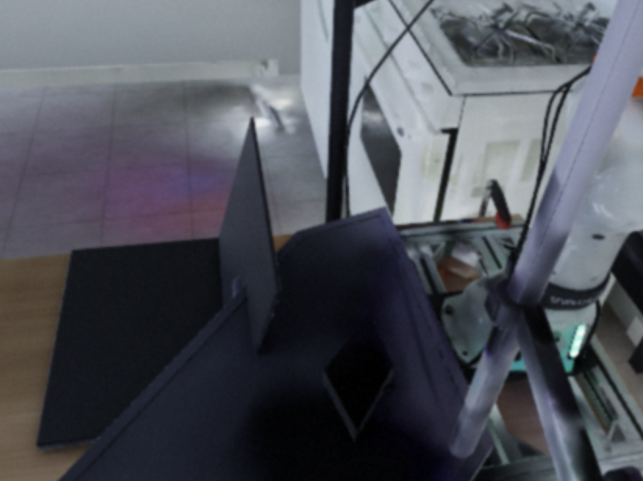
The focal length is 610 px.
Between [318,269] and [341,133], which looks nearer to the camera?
[318,269]

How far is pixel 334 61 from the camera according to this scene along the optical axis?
901mm

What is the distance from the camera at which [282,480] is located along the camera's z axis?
2.066ft

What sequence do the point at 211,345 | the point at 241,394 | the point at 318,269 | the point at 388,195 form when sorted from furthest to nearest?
the point at 388,195 > the point at 318,269 > the point at 211,345 > the point at 241,394

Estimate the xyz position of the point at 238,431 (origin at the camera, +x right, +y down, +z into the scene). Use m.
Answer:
(-0.090, 0.211, 0.671)

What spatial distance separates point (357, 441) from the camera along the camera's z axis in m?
0.66

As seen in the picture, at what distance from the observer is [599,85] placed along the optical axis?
364 mm

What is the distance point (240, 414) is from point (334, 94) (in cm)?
49.8

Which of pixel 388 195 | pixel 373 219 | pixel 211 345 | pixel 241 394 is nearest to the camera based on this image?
pixel 241 394

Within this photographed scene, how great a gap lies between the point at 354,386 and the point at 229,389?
0.15 meters

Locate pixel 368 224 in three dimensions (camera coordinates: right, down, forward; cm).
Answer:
(7.4, -2.5, 94.2)

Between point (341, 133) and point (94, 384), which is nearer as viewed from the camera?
point (94, 384)

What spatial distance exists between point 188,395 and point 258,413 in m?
0.09

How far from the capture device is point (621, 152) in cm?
60.7

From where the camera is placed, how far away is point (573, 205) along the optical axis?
0.42 meters

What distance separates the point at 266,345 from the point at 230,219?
0.999 feet

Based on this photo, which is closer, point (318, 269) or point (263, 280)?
point (263, 280)

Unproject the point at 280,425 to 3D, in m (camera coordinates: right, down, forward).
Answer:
(-0.045, 0.207, 0.678)

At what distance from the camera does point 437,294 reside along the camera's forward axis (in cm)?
96.5

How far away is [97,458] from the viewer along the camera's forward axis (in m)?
0.65

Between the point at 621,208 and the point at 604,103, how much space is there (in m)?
0.28

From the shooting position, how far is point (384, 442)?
662 millimetres

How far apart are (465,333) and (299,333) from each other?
26.1 cm
